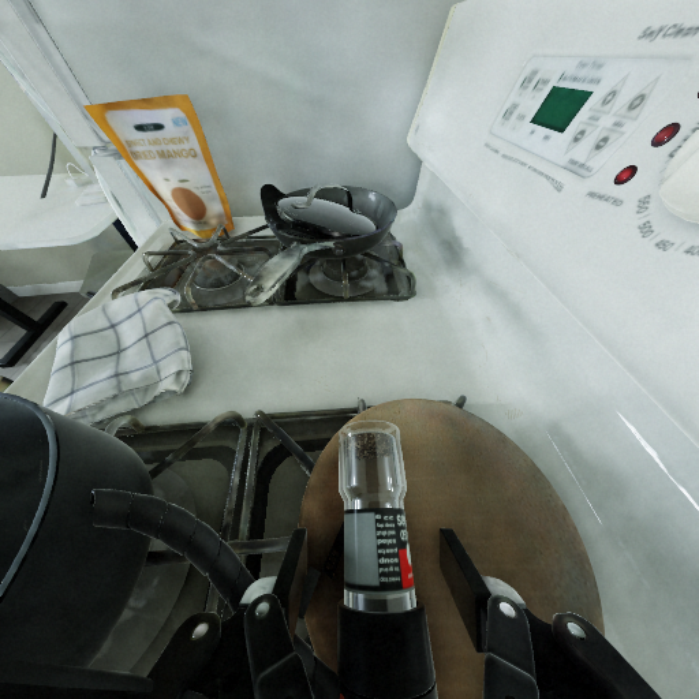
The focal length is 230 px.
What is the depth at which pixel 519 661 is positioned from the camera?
6.7 centimetres

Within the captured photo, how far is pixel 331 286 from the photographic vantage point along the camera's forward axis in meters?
0.409

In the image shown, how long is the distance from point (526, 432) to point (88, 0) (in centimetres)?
77.2

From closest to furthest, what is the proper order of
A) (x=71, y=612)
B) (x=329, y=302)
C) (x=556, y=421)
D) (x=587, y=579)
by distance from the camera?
(x=71, y=612), (x=587, y=579), (x=556, y=421), (x=329, y=302)

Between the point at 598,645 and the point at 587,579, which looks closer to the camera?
the point at 598,645

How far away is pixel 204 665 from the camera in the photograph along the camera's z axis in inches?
2.75

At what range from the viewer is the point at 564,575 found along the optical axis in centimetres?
13.5

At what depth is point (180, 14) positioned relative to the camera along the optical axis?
0.332 metres

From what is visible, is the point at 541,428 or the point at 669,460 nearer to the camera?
the point at 669,460

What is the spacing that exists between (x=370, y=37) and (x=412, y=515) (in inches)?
24.66

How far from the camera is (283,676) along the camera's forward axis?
0.202ft

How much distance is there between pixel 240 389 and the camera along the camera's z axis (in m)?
0.263

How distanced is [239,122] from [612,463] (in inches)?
26.69

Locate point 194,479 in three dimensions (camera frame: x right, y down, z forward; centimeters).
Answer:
(-15.2, 12.8, 22.8)

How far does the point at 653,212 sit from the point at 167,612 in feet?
1.314

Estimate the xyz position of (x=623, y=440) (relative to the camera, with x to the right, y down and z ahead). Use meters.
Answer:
(0.191, 0.063, 0.162)

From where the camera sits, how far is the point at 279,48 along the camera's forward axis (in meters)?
0.361
